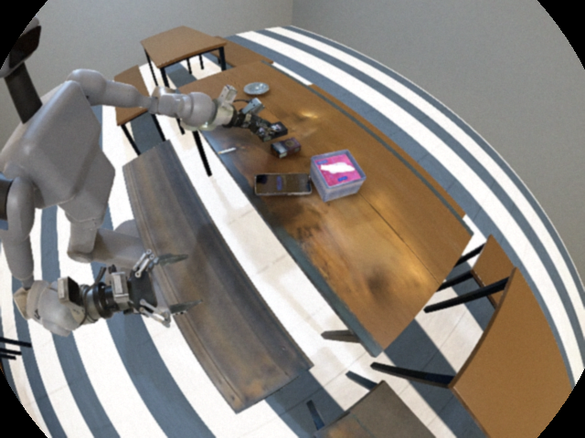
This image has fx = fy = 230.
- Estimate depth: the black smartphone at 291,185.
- 70 cm
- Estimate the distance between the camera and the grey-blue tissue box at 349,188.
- 67 cm
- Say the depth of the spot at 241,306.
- 82 cm
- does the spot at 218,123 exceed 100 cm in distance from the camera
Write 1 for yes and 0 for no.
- 0
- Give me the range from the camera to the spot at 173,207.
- 101 cm
